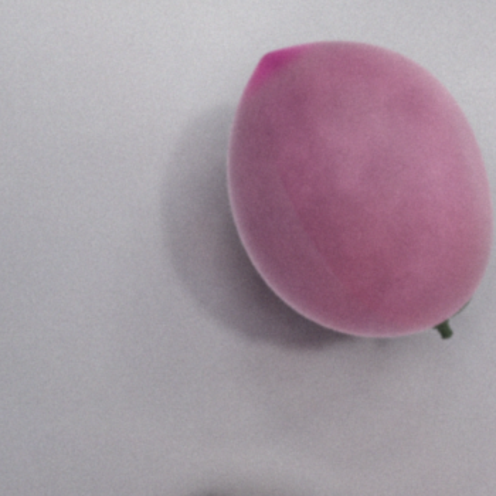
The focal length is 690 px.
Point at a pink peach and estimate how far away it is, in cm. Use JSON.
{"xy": [363, 173], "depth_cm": 12.2}
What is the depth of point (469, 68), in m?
0.212
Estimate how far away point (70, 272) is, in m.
0.159
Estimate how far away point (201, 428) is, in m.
0.157
